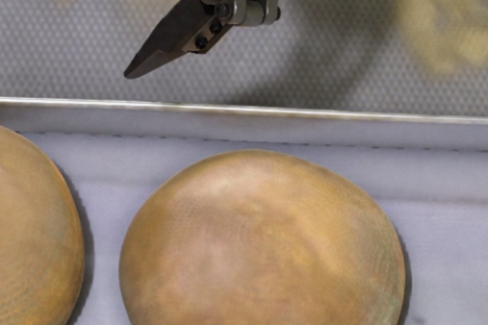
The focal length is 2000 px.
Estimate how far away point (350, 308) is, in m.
0.825
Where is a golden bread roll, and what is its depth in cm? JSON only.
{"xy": [248, 258], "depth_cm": 81.9}
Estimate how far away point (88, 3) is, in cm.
93.3
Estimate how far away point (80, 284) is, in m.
0.849
